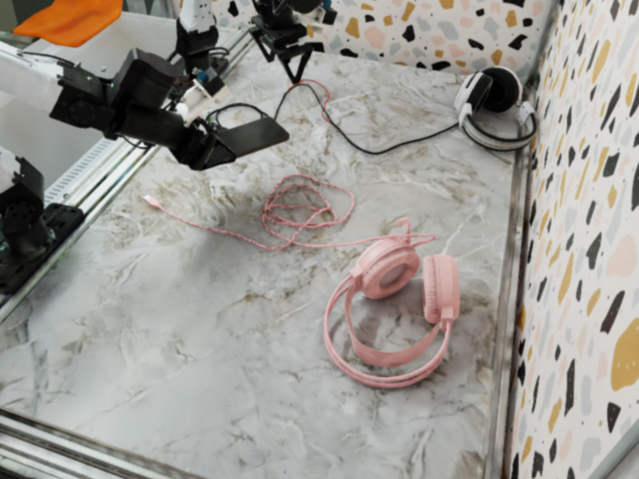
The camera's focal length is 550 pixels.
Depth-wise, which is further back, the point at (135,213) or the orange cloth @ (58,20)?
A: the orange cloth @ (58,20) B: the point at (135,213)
A
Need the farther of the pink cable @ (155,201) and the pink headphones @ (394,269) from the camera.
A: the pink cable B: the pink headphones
A
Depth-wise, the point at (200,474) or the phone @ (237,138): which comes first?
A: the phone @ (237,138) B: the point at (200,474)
B
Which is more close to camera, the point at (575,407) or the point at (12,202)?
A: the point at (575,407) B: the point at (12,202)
A
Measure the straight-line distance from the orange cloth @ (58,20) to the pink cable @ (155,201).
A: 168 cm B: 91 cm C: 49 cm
B
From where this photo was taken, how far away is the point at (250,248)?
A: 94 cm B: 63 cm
A
